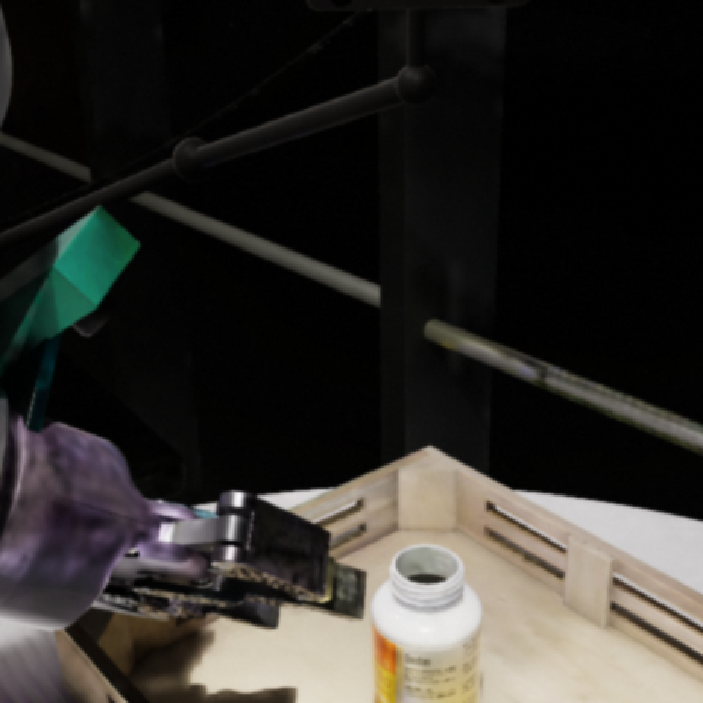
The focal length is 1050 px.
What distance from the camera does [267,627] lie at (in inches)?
19.15

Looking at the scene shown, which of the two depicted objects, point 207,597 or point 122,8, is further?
point 122,8

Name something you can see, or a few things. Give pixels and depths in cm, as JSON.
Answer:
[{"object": "white bottle", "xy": [404, 609], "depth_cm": 51.3}]

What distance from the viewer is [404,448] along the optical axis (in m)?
1.540

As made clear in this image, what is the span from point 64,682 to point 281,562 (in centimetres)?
26.0

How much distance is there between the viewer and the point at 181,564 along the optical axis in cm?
38.4

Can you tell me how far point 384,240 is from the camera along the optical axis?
1450 millimetres

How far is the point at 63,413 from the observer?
38.43 inches

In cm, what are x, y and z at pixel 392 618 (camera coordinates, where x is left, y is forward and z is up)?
(-2.0, 51.1, -13.1)

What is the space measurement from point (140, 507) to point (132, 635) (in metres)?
0.240

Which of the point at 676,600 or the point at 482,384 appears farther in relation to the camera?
the point at 482,384

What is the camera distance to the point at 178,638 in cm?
61.3

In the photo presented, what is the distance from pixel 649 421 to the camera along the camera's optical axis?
47.20 inches

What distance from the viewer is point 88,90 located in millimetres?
2110

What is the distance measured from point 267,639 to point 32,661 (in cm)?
13.8

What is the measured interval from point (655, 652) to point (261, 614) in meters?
0.245

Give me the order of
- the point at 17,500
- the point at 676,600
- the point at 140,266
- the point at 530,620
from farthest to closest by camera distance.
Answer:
1. the point at 140,266
2. the point at 530,620
3. the point at 676,600
4. the point at 17,500

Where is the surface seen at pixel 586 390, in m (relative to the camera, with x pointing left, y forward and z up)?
(-0.283, 1.268, -0.048)
